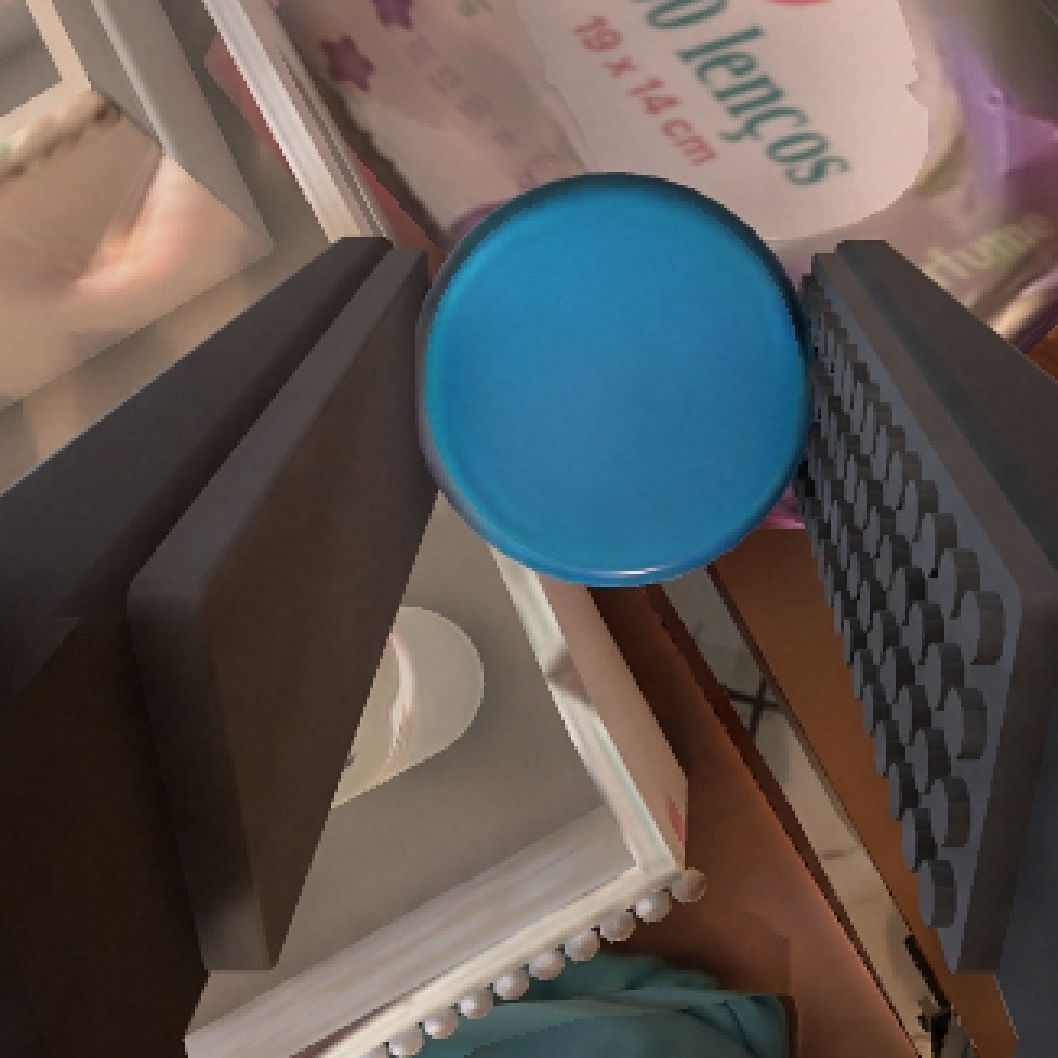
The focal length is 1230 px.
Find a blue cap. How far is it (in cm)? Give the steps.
Location: (592, 455)
Edges: (616, 172), (616, 586)
Apparent span = 586 - 172 = 414 px
Physical span: about 3.2 cm
Distance from the camera = focal length * physical span / apparent span = 1230 * 3.2 / 414 = 9.5 cm
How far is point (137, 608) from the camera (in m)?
0.048
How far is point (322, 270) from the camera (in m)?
0.090
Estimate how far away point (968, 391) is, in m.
0.067
